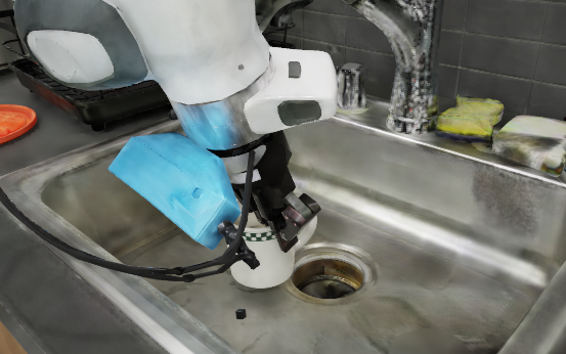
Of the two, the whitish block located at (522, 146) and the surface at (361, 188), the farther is the surface at (361, 188).
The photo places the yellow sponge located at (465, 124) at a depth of 61 cm.
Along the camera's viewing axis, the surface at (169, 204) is 38 cm out.
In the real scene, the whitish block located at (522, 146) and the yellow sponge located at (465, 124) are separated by 7 cm, point to point.
